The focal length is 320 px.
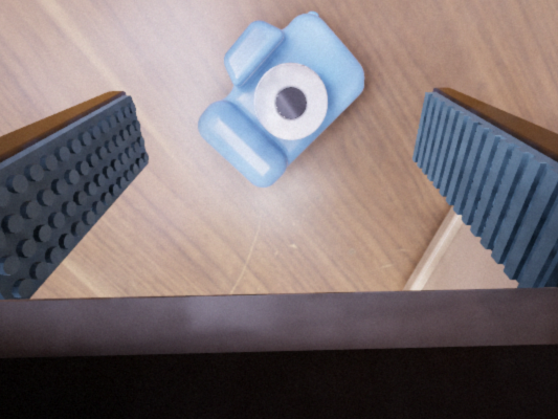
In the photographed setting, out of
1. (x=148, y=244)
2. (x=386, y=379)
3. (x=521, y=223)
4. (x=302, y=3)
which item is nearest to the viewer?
(x=386, y=379)

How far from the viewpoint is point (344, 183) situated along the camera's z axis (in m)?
0.197

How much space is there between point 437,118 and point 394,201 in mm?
122

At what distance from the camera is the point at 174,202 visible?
20.3 cm

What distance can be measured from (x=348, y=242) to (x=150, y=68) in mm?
158

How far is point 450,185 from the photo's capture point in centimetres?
7.8

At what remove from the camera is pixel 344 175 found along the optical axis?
0.195 meters

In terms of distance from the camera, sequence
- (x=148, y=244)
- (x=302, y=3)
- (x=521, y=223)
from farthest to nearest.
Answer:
1. (x=148, y=244)
2. (x=302, y=3)
3. (x=521, y=223)

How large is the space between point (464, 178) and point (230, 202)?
15.0 centimetres

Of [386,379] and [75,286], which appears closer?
[386,379]

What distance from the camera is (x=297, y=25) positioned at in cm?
14.7

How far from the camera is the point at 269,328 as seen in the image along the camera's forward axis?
0.99 inches

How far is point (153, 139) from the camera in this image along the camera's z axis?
0.621 feet

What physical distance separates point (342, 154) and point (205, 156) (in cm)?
8.3

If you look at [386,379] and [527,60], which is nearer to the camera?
[386,379]

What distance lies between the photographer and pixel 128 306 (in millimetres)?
27

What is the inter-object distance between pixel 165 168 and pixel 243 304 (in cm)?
18.4

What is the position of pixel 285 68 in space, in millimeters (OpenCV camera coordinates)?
(3, -60, 131)

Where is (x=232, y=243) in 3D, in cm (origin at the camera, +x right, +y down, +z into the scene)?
(-3.0, 2.2, 21.3)

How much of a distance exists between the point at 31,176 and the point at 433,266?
21.0 cm

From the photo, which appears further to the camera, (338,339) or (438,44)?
(438,44)

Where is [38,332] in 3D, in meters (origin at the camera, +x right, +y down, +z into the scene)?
(-0.018, 0.009, 0.026)

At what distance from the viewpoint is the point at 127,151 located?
0.090 metres
